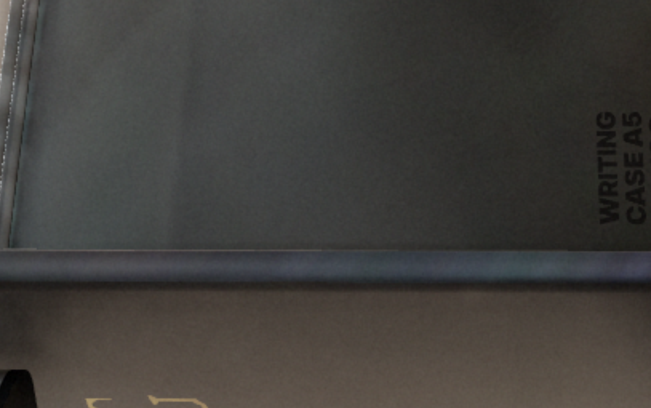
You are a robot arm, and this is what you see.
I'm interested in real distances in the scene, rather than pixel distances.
The distance from the point at (472, 335) to the point at (240, 183) is 15.4 centimetres.
The point at (472, 335) appears at a camera distance of 12.3 centimetres.
Measured from the camera, the point at (594, 348) is 12.7 centimetres away.
The point at (245, 234) and the point at (528, 384) differ in depth, and the closer of them is the point at (528, 384).
distance from the point at (479, 63) to the point at (528, 384) is roughly 14.7 centimetres
